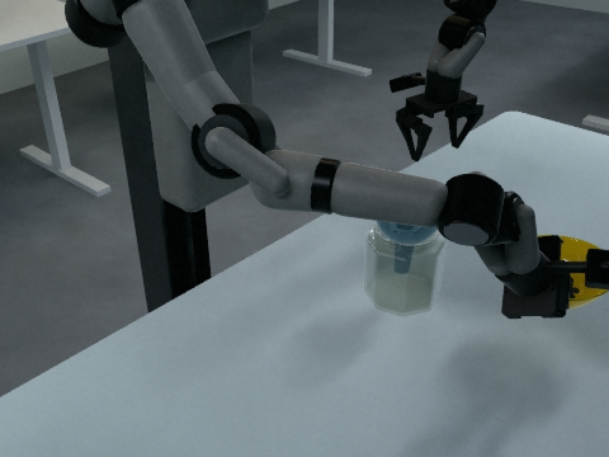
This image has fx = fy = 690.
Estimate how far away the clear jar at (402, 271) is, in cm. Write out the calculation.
Actual span ≈ 11.8 cm
Edge pixels: (364, 267), (442, 276)
Apparent span = √((442 − 364)² + (276 − 267)²) = 79 px
Distance from the camera = focal length × actual span ÷ apparent span = 690 × 11.8 ÷ 79 = 103.1 cm
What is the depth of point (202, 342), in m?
1.032
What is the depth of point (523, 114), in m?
1.691
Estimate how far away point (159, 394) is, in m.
0.945
